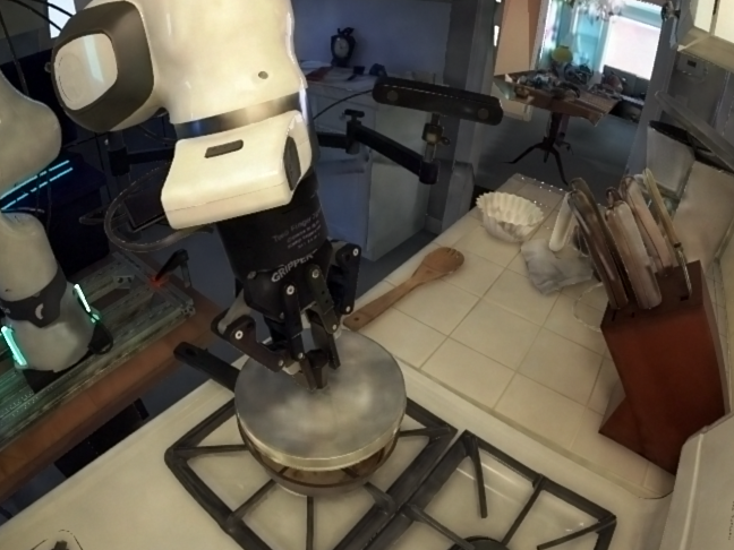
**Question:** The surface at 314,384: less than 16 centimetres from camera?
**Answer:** no

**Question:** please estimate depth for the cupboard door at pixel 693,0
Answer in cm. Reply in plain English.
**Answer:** Depth: 19.0 centimetres.

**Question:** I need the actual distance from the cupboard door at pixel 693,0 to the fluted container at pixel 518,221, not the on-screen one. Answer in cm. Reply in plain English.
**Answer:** 68.9 centimetres or so.

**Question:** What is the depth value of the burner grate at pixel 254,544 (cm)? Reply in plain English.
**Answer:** Depth: 34.4 centimetres.

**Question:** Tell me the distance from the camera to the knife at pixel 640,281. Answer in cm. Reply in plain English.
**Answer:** 36.1 centimetres, roughly.

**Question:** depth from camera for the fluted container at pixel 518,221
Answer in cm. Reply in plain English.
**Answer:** Approximately 86.9 centimetres.

